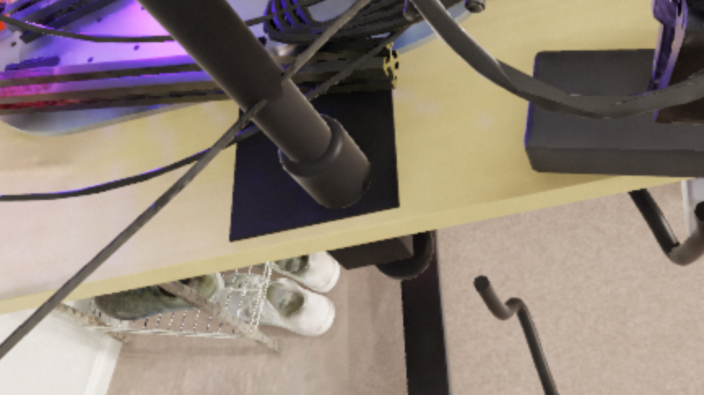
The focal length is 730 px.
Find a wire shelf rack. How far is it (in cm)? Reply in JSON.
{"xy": [191, 295], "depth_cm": 126.5}
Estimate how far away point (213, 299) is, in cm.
148.3
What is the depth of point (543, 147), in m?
0.39
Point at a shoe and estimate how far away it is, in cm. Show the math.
Position in the image: (290, 306)
Endpoints: (293, 331), (303, 289)
Size in pixels = √((303 - 293)² + (331 - 289)²) = 43 px
Real size ≈ 9.3 cm
Distance = focal length · real size / size in pixels = 730 · 9.3 / 43 = 157.9 cm
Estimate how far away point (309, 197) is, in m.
0.45
